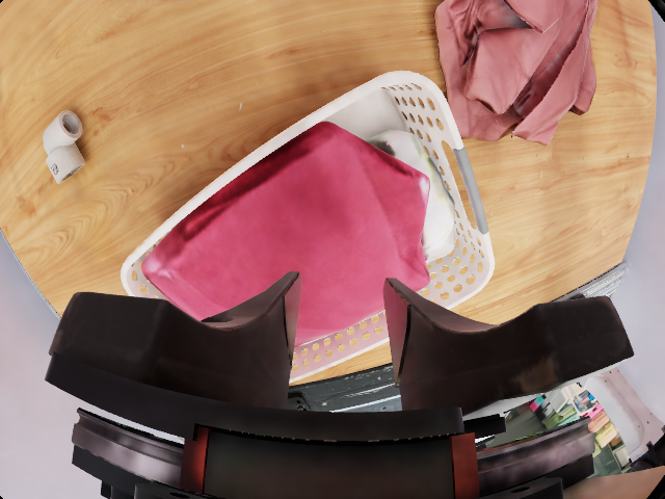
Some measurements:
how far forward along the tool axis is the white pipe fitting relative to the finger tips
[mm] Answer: Around 88 millimeters forward.
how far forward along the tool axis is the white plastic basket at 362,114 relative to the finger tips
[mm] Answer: Around 155 millimeters forward.
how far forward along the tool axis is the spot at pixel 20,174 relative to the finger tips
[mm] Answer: Around 104 millimeters forward.
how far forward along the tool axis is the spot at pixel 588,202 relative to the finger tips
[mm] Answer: Around 182 millimeters forward.
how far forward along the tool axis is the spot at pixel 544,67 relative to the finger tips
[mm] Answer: Around 189 millimeters forward.
